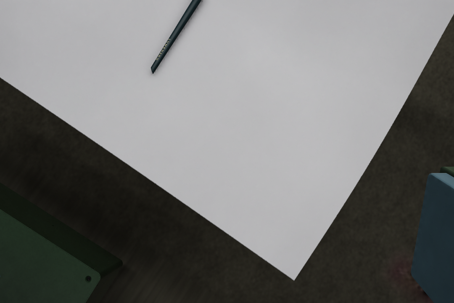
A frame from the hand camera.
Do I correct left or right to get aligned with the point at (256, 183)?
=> right
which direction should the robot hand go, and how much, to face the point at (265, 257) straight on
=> right by 4.8 cm; down by 15.1 cm
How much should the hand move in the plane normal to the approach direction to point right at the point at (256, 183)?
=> right by 4.1 cm; down by 9.3 cm
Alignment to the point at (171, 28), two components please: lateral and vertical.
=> left by 3.9 cm; up by 4.3 cm
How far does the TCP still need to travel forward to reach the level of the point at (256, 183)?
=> 25.3 cm
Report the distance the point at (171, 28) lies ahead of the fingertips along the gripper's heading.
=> 31.8 cm
